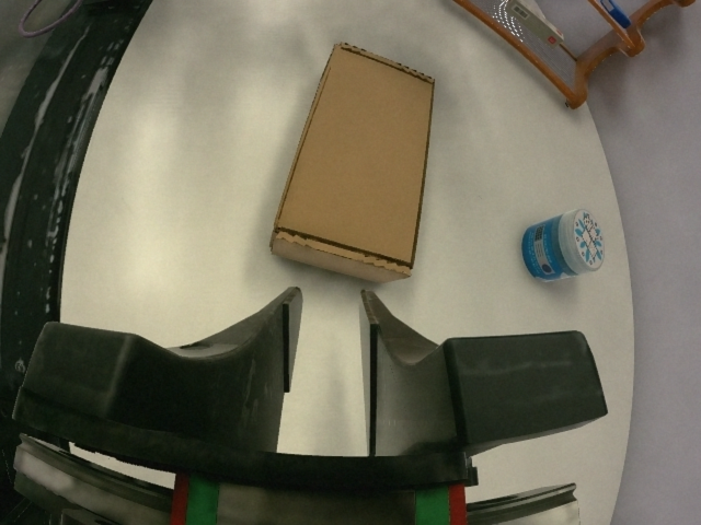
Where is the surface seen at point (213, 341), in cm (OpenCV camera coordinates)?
(-3.5, 2.0, 7.8)

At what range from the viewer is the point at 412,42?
331 millimetres

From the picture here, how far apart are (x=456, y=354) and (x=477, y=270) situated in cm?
28.0

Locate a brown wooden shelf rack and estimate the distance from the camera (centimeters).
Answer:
[551, 67], 38.9 centimeters

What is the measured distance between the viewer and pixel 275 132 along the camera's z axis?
0.259m

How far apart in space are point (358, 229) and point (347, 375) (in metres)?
0.112

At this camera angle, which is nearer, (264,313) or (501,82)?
(264,313)

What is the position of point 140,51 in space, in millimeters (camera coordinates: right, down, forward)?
(-210, -211, 233)

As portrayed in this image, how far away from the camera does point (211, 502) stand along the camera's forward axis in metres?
0.023

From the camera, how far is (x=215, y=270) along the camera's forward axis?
226mm

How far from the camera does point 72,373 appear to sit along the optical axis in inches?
1.17

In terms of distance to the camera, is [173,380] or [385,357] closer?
[173,380]

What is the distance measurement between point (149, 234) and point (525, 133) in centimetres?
42.7

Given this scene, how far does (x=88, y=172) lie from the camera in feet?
0.671

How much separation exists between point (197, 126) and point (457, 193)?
245 mm

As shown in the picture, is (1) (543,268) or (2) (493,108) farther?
(2) (493,108)

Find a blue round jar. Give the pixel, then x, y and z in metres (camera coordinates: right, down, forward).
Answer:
[536, 249], at (0.186, -0.013, 0.292)

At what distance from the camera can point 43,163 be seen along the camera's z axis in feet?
0.621

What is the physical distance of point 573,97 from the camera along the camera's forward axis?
37.9cm

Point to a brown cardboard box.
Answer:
(343, 196)
